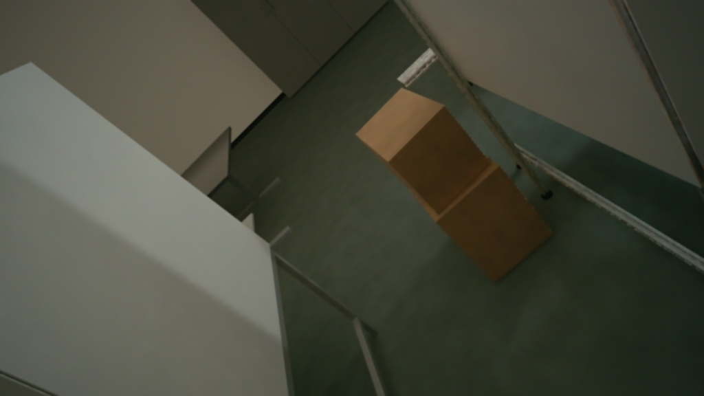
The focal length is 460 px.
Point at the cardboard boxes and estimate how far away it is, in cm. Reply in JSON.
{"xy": [501, 221], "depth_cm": 184.4}
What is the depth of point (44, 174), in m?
1.124
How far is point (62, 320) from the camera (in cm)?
85.9
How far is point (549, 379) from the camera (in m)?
1.571
